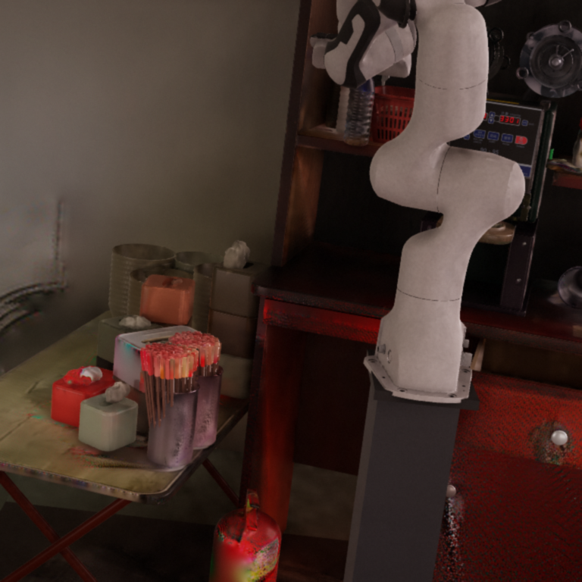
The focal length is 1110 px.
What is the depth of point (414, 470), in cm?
189.8
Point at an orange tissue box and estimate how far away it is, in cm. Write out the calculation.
Location: (172, 308)
Opposite edges: (140, 310), (193, 307)
Apparent size = sqrt((193 - 140)**2 + (310 - 307)**2) = 53 px
True size ~ 12.5 cm
Depth = focal length * true size / apparent size = 1110 * 12.5 / 53 = 261.8 cm
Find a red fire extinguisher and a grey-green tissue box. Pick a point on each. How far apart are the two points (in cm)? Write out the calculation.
Red fire extinguisher: pixel (236, 550), depth ~ 224.5 cm
Grey-green tissue box: pixel (115, 413), depth ~ 220.8 cm
Gap across the image ~ 36.9 cm
Depth gap = 224.5 - 220.8 = 3.7 cm
Distance = sqrt(gap across the image**2 + depth gap**2) = sqrt(36.9**2 + 3.7**2) = 37.1 cm
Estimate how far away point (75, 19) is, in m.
3.100
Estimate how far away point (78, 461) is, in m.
2.169
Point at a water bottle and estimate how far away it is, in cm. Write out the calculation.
Location: (359, 136)
Opposite edges: (348, 109), (372, 112)
Apparent size = sqrt((372 - 348)**2 + (112 - 109)**2) = 24 px
True size ~ 5.2 cm
Depth = focal length * true size / apparent size = 1110 * 5.2 / 24 = 240.5 cm
